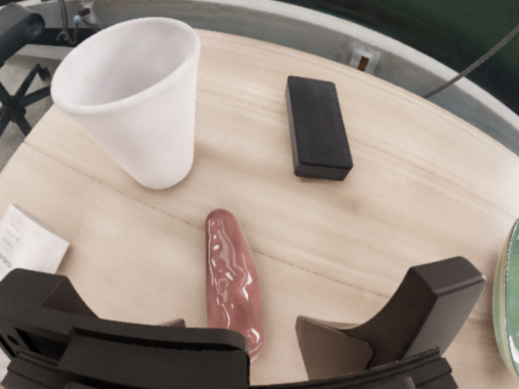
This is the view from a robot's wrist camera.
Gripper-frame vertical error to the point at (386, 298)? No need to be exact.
down: 3 cm

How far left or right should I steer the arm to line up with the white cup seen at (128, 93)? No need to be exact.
left: 10 cm

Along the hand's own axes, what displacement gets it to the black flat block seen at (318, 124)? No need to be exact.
right: 8 cm, up: 10 cm, forward: 15 cm

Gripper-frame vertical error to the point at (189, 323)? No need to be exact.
down: 4 cm

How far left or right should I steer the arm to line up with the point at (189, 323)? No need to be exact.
left: 4 cm

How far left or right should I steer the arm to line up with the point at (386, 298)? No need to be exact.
right: 13 cm

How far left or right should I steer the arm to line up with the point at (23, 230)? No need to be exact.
left: 18 cm

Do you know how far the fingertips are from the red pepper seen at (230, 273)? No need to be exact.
4 cm

